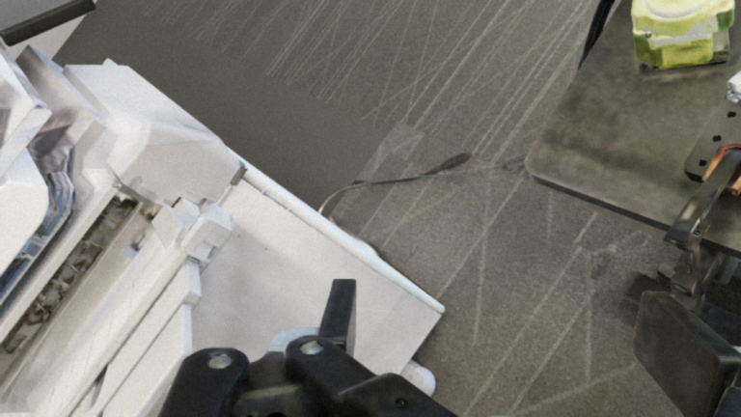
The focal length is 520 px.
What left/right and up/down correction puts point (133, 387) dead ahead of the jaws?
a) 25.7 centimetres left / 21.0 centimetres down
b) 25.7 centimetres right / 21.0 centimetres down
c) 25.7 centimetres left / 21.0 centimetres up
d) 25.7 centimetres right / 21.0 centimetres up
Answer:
a
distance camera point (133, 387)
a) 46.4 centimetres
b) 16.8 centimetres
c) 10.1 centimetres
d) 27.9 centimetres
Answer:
a
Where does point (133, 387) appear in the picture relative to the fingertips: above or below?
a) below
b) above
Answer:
a
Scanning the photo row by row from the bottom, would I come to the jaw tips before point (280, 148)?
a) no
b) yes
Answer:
b
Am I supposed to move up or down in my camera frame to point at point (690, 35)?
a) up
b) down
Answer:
a
